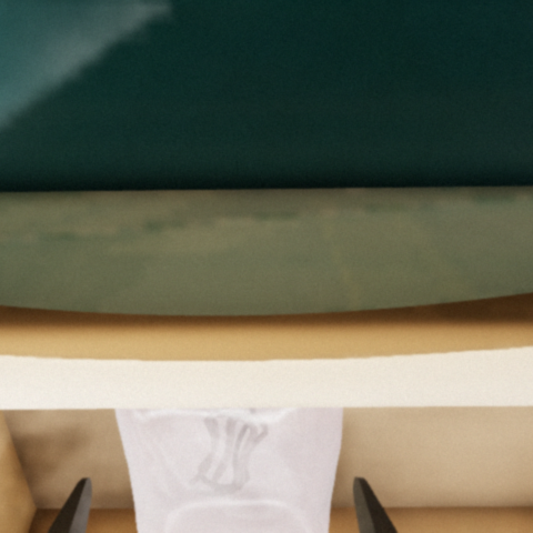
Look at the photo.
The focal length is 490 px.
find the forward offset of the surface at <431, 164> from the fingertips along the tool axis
22 mm
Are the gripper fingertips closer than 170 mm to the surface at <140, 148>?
yes
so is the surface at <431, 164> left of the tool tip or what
no
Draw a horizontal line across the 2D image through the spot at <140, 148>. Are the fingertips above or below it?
below
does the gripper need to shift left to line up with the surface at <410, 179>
no
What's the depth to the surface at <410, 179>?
95 mm
